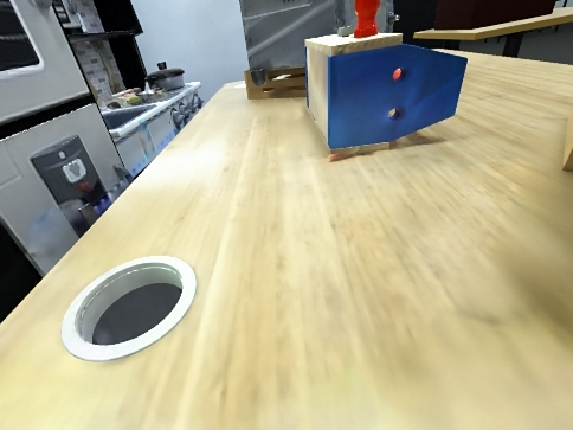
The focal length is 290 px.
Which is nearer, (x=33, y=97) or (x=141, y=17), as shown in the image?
(x=33, y=97)

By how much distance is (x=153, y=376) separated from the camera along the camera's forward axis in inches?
5.63

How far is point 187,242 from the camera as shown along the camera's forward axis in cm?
24.5

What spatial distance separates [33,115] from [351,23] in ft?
1.833

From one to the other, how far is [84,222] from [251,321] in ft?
1.477

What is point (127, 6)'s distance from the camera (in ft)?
3.056

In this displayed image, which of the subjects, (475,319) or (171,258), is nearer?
(475,319)

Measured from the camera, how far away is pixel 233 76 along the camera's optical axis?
1456 mm

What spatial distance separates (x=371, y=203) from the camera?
0.907 ft

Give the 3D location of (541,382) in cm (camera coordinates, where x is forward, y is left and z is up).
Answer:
(13.9, -10.7, -7.3)

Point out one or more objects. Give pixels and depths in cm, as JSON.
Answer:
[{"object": "table grommet", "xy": [73, 339], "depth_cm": 16.2}, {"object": "red toy screwdriver", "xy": [368, 1], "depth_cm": 32.7}]

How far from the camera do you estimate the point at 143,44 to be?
1295mm

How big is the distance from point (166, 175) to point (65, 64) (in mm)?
297

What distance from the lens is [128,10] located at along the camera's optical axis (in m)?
0.937

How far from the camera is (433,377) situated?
14.1 cm

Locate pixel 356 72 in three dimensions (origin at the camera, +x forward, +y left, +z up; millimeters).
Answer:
(332, -68, 150)

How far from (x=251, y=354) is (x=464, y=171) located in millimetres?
274

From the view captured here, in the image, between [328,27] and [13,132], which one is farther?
[328,27]
